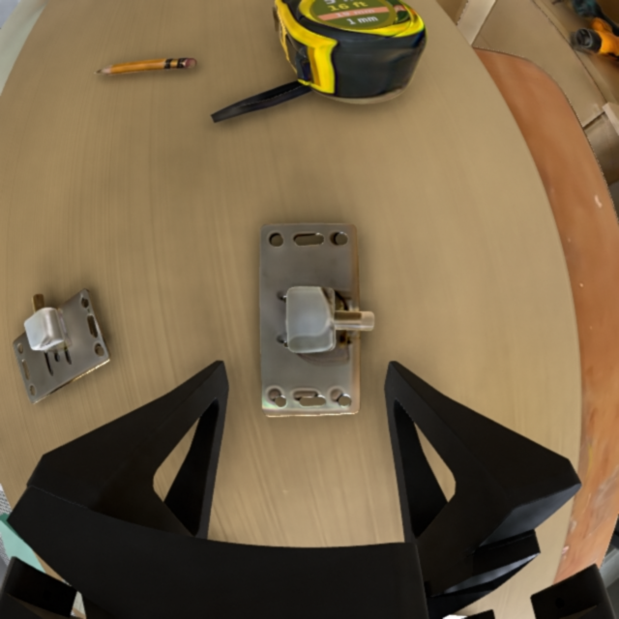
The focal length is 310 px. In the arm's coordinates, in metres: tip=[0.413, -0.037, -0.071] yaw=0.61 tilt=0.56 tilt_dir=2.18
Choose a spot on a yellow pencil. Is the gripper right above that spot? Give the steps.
Yellow pencil: at (160, 64)
Going straight down, the gripper lands at: (306, 372)
Error right in the image ~ -0.085 m
Error up in the image ~ 0.167 m
Image right, in the arm's axes = (cos(yaw), sin(yaw)) = (cos(0.61), sin(0.61)) = (0.820, 0.573)
Image up, in the arm's axes = (-sin(yaw), cos(yaw)) = (-0.573, 0.820)
Move = error right * image right + error up * image up = -0.085 * (0.820, 0.573) + 0.167 * (-0.573, 0.820) = (-0.165, 0.088) m
Goal = tip + move = (0.413, -0.037) + (-0.165, 0.088) = (0.248, 0.051) m
Length of the move = sqrt((-0.165)**2 + 0.088**2) = 0.187 m
Lined up (within 0.02 m)? 0.187 >= 0.02, so no
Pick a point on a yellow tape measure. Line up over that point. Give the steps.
Yellow tape measure: at (332, 44)
Going straight down, the gripper lands at: (306, 372)
Error right in the image ~ 0.011 m
Error up in the image ~ 0.128 m
Image right, in the arm's axes = (cos(yaw), sin(yaw)) = (cos(0.61), sin(0.61)) = (0.820, 0.573)
Image up, in the arm's axes = (-sin(yaw), cos(yaw)) = (-0.573, 0.820)
Move = error right * image right + error up * image up = 0.011 * (0.820, 0.573) + 0.128 * (-0.573, 0.820) = (-0.064, 0.111) m
Goal = tip + move = (0.413, -0.037) + (-0.064, 0.111) = (0.349, 0.074) m
Length of the move = sqrt((-0.064)**2 + 0.111**2) = 0.128 m
Lined up to begin with (within 0.02 m)? 0.128 >= 0.02, so no
